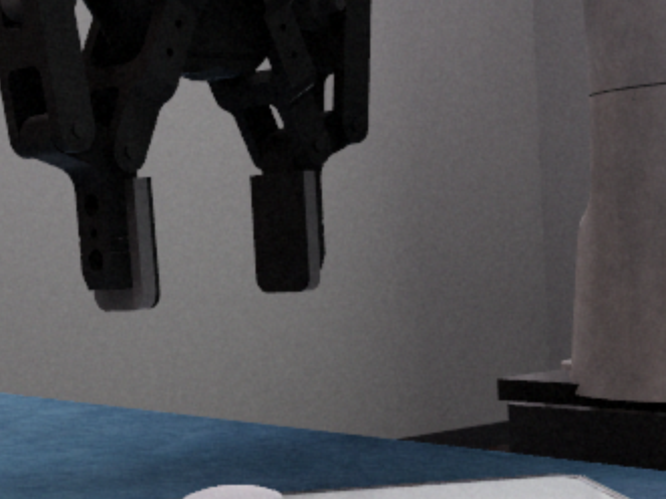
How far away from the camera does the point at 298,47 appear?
0.48 meters

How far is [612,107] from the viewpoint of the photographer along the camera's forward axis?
737 millimetres

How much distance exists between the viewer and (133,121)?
1.432 ft

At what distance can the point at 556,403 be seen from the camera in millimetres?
761

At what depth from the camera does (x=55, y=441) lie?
69.4 cm

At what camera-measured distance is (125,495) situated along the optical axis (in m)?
0.54

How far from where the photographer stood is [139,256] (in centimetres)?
43.7
